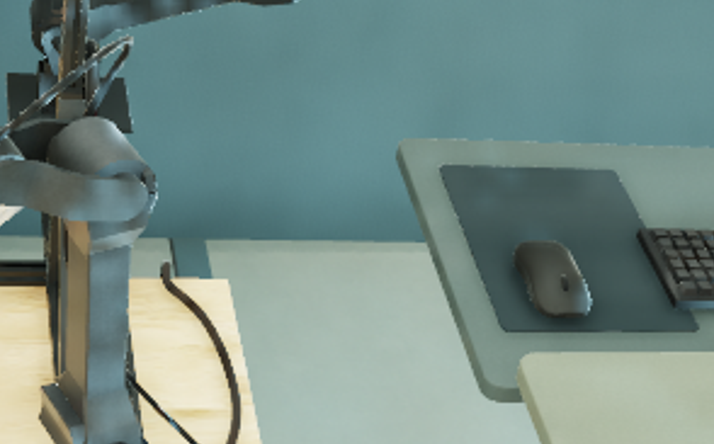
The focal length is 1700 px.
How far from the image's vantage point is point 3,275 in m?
1.76

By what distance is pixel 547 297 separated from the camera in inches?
68.22

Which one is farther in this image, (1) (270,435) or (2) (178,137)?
(2) (178,137)

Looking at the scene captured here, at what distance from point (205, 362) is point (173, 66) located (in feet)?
4.15

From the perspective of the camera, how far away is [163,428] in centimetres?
163.3

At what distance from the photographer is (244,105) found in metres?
2.98

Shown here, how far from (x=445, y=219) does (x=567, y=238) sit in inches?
5.32

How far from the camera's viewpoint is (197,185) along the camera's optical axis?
3063 mm

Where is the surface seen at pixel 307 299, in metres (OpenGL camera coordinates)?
(-0.089, -0.140, -3.088)

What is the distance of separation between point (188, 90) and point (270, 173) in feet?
0.77

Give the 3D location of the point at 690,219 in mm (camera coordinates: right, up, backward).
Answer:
(383, 3, -1938)

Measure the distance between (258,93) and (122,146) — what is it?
1.74 m

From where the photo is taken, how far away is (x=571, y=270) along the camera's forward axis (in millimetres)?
1755

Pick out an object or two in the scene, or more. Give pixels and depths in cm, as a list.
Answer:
- computer mouse (557, 268): 175.1 cm

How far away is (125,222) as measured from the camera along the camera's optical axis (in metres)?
1.25

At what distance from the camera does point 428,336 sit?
3.06 meters
